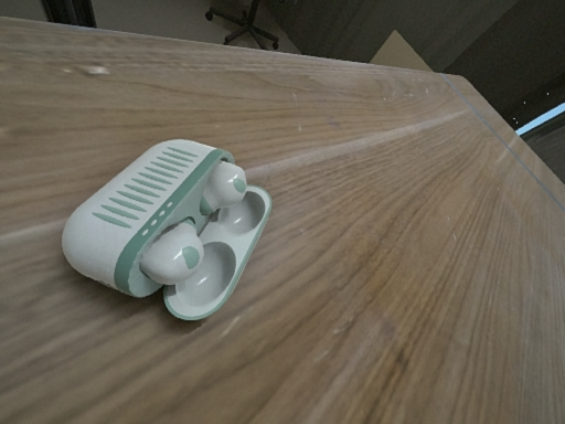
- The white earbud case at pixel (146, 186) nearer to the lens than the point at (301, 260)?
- yes
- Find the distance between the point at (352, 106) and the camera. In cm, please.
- I'd estimate 21.5 cm.
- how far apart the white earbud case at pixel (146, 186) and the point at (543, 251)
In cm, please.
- About 42.4 cm apart.
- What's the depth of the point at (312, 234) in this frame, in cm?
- 12.1 cm or so.
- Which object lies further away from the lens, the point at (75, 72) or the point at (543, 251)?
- I'd go with the point at (543, 251).
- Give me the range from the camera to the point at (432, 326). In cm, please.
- The depth is 12.9 cm.
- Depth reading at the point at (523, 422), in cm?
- Close to 12.7 cm.
